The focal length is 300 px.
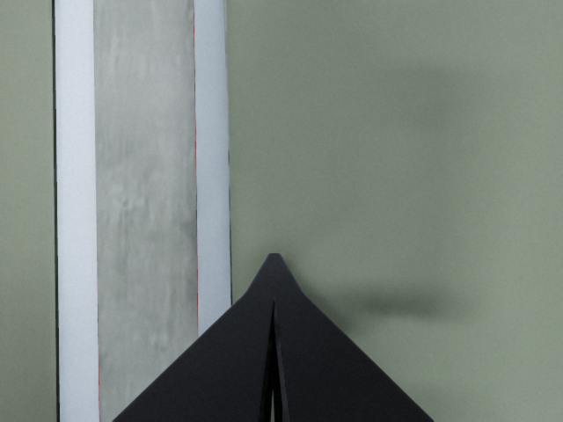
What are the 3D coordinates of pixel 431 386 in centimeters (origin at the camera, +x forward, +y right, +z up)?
(11.1, 5.5, -6.5)

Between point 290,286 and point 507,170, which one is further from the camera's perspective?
point 507,170

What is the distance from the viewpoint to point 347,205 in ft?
0.381

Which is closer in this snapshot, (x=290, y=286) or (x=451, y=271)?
(x=290, y=286)

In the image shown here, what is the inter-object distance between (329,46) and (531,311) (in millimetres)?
124

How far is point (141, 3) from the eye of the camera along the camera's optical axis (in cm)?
12.6

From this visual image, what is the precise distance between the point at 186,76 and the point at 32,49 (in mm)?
65

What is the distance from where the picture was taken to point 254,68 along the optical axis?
12.0 cm

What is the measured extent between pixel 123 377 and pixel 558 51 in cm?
20.6

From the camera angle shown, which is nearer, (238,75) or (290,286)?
(290,286)

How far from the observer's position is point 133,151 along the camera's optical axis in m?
0.124

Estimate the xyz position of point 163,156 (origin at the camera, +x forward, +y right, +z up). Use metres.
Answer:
(0.123, -0.048, 0.022)

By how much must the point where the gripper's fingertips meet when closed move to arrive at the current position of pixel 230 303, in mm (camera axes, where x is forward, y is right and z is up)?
(4, -17, -16)

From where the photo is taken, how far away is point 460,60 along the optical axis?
11.3 cm

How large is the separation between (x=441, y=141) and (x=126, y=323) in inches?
5.60

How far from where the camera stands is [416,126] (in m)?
0.115

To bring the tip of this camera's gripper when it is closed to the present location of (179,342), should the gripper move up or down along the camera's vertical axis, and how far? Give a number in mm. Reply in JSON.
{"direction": "down", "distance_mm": 32}

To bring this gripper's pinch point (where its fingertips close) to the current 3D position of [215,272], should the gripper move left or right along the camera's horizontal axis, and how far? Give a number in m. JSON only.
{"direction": "left", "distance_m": 0.022}

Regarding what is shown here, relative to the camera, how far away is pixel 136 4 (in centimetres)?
12.6

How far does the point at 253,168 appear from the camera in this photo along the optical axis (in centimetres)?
11.9

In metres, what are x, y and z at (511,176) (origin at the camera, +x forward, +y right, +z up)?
(0.111, 0.084, 0.013)

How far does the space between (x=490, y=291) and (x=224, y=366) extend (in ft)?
0.347

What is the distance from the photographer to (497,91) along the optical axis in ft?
0.367

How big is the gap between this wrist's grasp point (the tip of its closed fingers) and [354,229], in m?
0.033

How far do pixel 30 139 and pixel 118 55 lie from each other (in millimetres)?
50
